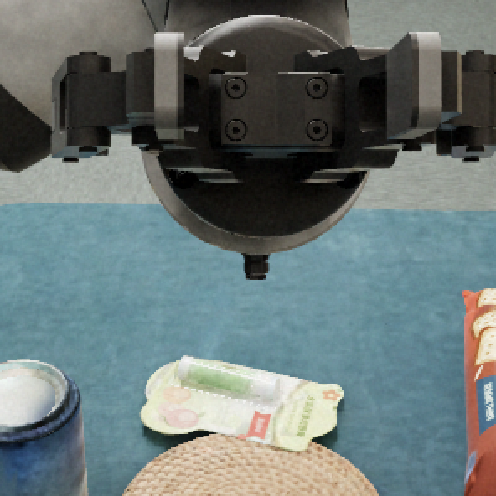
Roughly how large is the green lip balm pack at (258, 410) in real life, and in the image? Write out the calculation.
True size ≈ 12.5 cm
Opposite edges: (146, 388), (334, 425)
Size in the image = √((334 - 146)² + (425 - 388)²) = 192 px
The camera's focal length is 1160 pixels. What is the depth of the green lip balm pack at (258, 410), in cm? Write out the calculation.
Depth = focal length · true size / size in the image = 1160 · 12.5 / 192 = 75.5 cm
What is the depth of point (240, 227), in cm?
38.3
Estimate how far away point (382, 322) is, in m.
0.83
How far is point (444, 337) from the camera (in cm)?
81.5
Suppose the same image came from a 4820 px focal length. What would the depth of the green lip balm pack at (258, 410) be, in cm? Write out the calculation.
Depth = focal length · true size / size in the image = 4820 · 12.5 / 192 = 313.8 cm
